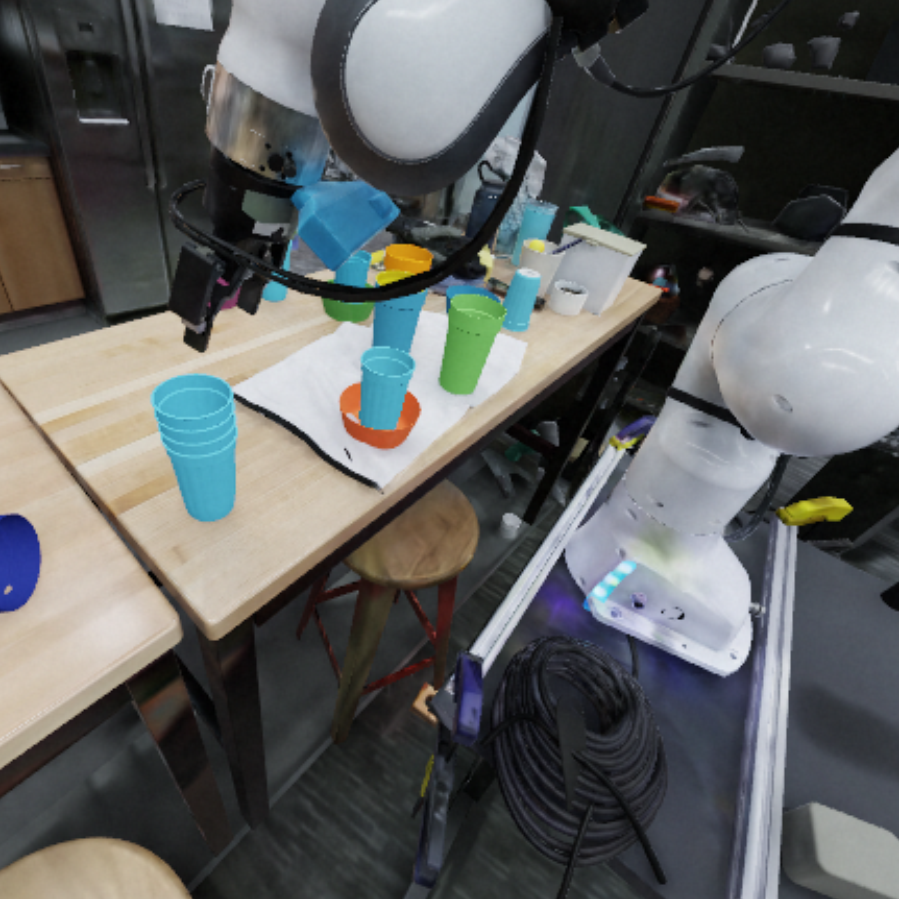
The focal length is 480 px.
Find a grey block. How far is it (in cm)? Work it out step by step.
Position in the image: (818, 849)
Edges: (838, 898), (867, 824)
Size in pixels = sqrt((867 - 838)^2 + (898 - 824)^2) = 79 px
Physical size: about 6.5 cm
Depth = focal length * physical size / size in pixels = 480 * 6.5 / 79 = 39.5 cm
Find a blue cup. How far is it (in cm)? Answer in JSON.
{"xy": [186, 391], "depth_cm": 49.5}
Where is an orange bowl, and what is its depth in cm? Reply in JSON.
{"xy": [405, 422], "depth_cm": 72.8}
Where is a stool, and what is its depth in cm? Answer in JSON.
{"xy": [436, 543], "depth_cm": 97.9}
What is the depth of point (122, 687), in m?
0.480
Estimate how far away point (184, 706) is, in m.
0.581
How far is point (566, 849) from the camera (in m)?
0.400
